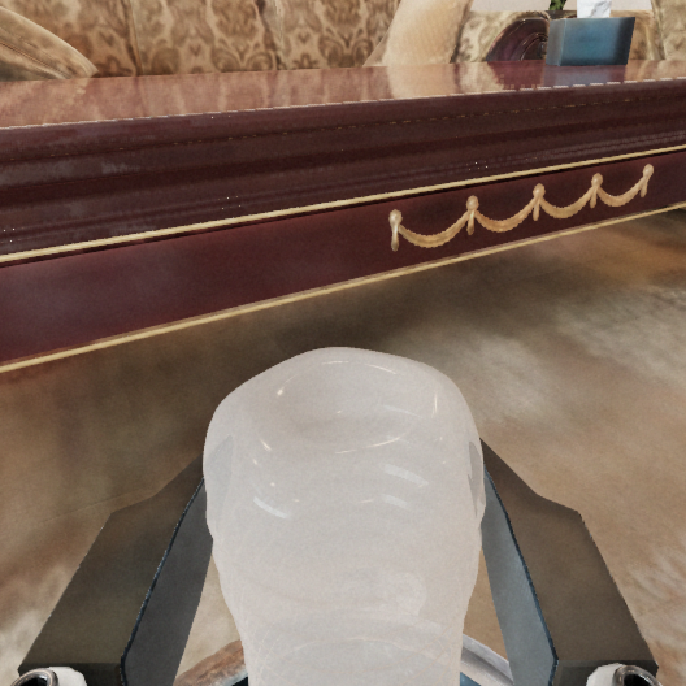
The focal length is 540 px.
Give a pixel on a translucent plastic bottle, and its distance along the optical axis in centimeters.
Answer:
[305, 474], 8.6 centimeters

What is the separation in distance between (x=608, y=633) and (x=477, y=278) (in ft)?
4.589

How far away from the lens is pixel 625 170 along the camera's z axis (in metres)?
0.756

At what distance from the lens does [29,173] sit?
410 millimetres

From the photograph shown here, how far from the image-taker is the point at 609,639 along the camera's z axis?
0.228ft

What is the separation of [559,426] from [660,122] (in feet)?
1.592

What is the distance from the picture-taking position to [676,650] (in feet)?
1.826

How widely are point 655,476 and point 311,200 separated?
2.050 ft

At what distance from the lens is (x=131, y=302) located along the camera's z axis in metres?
0.508

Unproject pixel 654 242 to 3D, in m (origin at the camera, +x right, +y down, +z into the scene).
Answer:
(0.958, -0.311, 1.616)

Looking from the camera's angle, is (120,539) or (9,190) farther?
(9,190)

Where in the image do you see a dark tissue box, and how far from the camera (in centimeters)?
(594, 46), 107.7 centimeters

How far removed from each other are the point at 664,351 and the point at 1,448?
1.204 metres

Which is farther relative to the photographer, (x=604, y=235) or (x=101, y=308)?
(x=604, y=235)

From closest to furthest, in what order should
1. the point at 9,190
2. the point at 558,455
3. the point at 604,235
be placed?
1. the point at 9,190
2. the point at 558,455
3. the point at 604,235

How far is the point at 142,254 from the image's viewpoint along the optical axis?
0.493m

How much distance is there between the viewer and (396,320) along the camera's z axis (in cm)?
122.2

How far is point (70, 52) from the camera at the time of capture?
5.139 ft

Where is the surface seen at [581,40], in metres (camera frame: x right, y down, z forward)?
(0.495, -0.628, 1.075)
